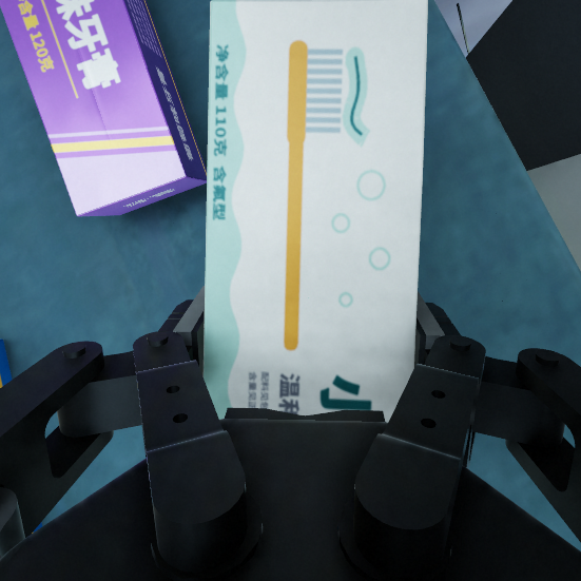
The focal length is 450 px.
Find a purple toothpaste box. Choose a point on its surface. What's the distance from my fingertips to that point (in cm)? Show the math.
Where the fingertips would meet: pixel (308, 315), depth ≈ 15.4 cm
Purple toothpaste box: pixel (107, 138), depth ≈ 20.0 cm
Forward = object depth − fingertip depth = 20.0 − 15.4 = 4.6 cm
Right of the fingertips ≈ -8.9 cm
Down from the fingertips ≈ -7.2 cm
Straight-line distance = √(forward² + right² + down²) = √(4.6² + (-8.9)² + (-7.2)²) = 12.3 cm
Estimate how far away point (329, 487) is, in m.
0.069
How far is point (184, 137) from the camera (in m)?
0.216
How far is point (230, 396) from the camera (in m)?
0.123
